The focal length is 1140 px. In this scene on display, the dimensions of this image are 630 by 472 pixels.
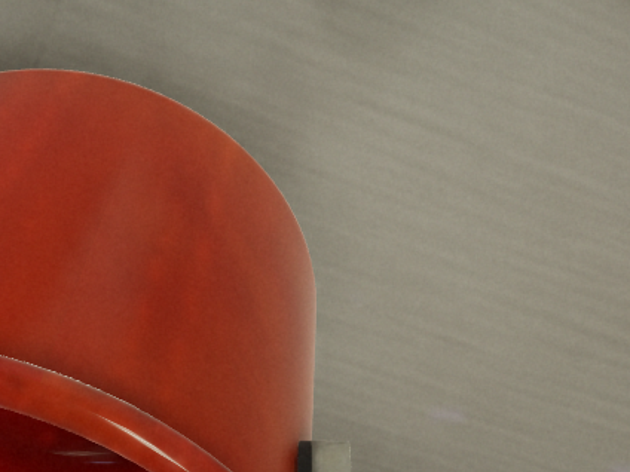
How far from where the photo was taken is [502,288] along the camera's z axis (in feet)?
0.774

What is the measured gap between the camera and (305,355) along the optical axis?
0.159 metres

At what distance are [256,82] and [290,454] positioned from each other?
0.313 feet

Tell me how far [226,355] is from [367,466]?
14.0 cm

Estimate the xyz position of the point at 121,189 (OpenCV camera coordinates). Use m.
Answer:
(-0.024, -0.006, 0.142)

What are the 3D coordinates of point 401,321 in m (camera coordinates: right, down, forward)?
(0.018, 0.018, 0.241)

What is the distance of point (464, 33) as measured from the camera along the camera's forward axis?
0.207m

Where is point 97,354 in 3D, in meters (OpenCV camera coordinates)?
(-0.022, 0.012, 0.115)

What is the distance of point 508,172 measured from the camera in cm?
22.2

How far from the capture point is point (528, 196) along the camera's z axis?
0.224 meters

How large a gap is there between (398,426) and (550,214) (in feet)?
0.206

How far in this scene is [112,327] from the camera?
12.0 centimetres

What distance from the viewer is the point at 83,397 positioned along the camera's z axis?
0.103 m

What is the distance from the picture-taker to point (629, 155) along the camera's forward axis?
21.9cm

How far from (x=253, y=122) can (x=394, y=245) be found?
1.54 inches

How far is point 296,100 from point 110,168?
0.075 metres

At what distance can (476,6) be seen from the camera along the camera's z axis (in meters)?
0.204
